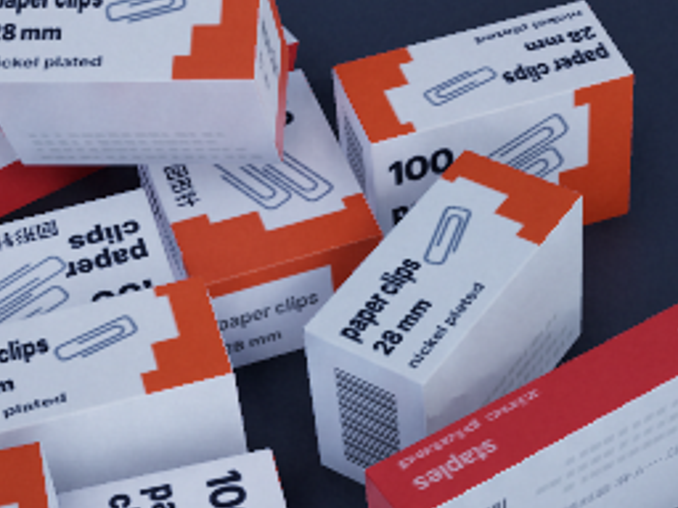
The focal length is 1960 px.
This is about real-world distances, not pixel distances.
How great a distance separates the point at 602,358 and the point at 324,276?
0.210 ft

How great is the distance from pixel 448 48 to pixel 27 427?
0.377ft

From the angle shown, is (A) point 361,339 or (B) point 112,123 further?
(B) point 112,123

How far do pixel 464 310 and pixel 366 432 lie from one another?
0.03m

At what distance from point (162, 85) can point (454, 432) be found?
8.4cm

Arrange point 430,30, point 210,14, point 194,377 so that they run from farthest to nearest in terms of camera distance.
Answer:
point 430,30 > point 210,14 > point 194,377

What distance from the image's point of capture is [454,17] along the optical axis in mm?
443

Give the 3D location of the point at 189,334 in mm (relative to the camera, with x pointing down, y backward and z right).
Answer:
(14, -330, -25)

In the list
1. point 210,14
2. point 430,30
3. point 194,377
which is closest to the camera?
point 194,377

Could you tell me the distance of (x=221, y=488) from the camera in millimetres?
322

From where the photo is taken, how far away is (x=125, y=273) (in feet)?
1.18

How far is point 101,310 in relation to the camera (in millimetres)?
335

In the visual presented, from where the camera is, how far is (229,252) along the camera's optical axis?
1.182 feet

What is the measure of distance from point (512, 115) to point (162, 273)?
0.07 meters

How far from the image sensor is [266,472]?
323 mm

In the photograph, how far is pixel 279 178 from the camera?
373mm

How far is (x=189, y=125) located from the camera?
0.36 m

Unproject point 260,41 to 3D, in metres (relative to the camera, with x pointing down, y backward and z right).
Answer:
(-0.038, -0.348, -0.014)

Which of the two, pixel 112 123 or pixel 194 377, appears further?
pixel 112 123

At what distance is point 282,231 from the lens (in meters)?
0.36

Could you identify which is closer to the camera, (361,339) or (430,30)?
(361,339)

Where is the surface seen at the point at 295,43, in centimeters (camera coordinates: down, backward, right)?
(-4.5, -42.1, -0.9)
